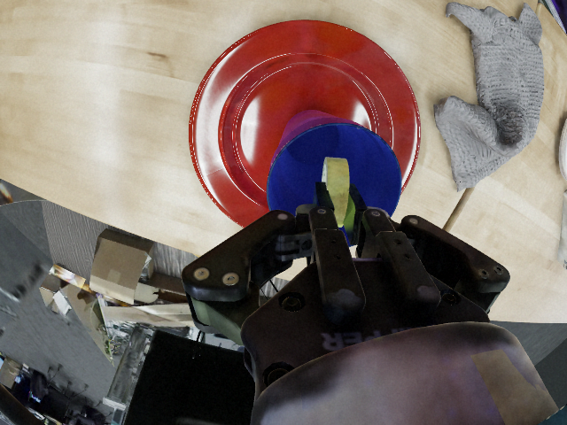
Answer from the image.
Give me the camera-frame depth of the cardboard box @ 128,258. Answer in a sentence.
The cardboard box @ 128,258 sits about 1343 mm away.
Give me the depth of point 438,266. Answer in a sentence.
Point 438,266 sits about 117 mm away.
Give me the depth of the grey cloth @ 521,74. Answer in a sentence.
The grey cloth @ 521,74 sits about 225 mm away.
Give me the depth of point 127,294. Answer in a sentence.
Point 127,294 sits about 1329 mm away.
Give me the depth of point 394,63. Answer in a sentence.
Point 394,63 sits about 234 mm away.
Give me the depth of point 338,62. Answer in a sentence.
Point 338,62 sits about 248 mm away.
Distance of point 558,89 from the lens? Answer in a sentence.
The camera is 244 mm from point 558,89.
